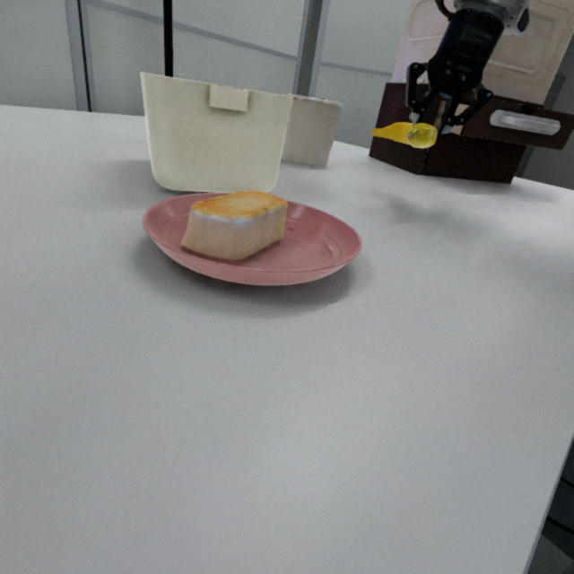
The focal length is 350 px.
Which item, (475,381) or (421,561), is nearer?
(421,561)

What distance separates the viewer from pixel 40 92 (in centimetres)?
105.2

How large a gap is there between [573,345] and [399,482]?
21.5 cm

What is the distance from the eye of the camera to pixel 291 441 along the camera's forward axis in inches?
6.29

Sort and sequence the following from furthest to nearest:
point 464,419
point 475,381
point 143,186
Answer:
point 143,186 → point 475,381 → point 464,419

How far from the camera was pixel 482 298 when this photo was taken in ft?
1.059

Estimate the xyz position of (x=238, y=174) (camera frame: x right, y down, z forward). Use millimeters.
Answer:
(-67, -154, 482)

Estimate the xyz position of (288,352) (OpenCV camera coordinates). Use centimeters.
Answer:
(0.1, 4.0, 21.5)

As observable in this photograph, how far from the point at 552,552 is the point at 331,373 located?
42.65 inches

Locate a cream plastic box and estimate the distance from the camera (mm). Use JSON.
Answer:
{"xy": [191, 119], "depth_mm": 425}

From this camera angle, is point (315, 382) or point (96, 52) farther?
point (96, 52)

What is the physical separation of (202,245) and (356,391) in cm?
17.9

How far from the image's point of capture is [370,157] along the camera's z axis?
44.78 inches

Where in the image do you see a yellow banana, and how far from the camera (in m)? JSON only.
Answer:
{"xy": [409, 134], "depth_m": 0.489}

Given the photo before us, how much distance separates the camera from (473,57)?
1.647ft

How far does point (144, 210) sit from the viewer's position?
1.309 feet

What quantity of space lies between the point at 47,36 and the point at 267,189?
1009 millimetres

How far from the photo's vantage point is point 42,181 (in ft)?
1.434

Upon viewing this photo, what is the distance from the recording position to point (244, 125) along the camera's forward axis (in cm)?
44.9

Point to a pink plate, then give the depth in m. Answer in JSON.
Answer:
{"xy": [292, 262], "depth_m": 0.319}
